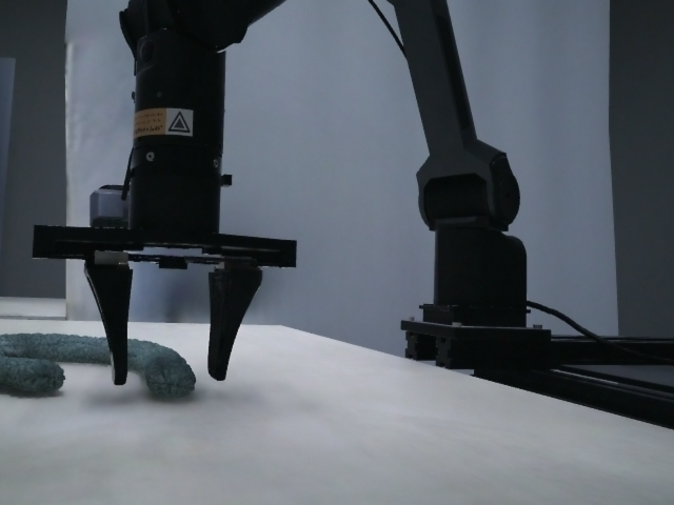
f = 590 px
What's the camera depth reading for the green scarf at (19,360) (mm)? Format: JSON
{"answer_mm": 365}
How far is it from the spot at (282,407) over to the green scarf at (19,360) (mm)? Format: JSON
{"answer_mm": 170}
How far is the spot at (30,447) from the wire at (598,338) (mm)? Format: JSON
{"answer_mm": 568}
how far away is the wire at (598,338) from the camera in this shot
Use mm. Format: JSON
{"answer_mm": 639}
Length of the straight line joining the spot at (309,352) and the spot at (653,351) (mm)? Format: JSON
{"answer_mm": 383}
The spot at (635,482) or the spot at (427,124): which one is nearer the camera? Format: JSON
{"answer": "spot at (635,482)"}
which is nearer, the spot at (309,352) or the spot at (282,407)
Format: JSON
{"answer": "spot at (282,407)"}
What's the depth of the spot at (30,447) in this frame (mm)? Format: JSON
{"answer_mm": 245}
